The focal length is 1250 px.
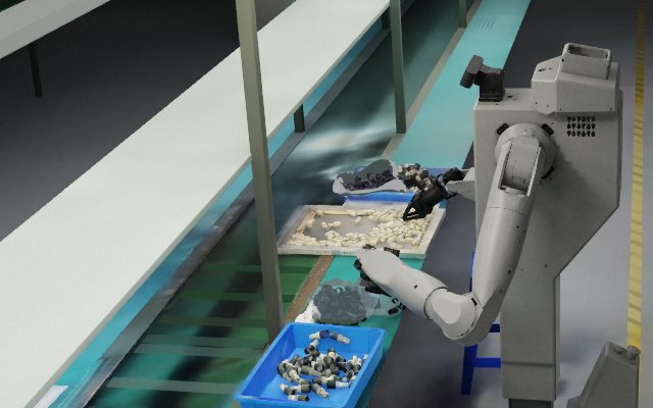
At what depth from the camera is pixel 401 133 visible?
17.663 ft

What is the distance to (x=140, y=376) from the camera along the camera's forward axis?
345.8 cm

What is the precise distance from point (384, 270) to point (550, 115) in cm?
60.1

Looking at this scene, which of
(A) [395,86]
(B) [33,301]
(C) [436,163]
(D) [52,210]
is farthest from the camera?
(A) [395,86]

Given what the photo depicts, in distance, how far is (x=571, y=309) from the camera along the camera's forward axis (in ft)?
17.36

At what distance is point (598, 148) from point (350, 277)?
1.03 metres

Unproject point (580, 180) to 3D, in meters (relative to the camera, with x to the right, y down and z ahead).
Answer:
(0.674, -0.064, 3.310)

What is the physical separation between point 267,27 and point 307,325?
1726 mm

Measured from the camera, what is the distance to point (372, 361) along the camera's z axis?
3.35 metres

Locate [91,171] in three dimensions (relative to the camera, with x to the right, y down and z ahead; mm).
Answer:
(-630, -86, 3335)

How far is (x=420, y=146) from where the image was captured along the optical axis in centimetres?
520.0

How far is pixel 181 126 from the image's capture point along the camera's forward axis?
3672 millimetres

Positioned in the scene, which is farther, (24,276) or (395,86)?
(395,86)

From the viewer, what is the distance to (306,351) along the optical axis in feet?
11.36

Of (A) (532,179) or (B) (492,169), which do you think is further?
(B) (492,169)

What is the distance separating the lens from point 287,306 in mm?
3825

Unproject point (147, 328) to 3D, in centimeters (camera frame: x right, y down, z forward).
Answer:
(-53.8, 37.5, 374.0)

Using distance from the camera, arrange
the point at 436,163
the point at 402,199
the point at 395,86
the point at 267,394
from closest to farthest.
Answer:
the point at 267,394 → the point at 402,199 → the point at 436,163 → the point at 395,86

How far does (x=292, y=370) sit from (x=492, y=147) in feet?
2.64

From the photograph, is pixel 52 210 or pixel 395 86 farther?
pixel 395 86

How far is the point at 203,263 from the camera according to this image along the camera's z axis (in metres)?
4.19

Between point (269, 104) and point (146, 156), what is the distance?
546 mm

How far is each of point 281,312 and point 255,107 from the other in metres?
0.61
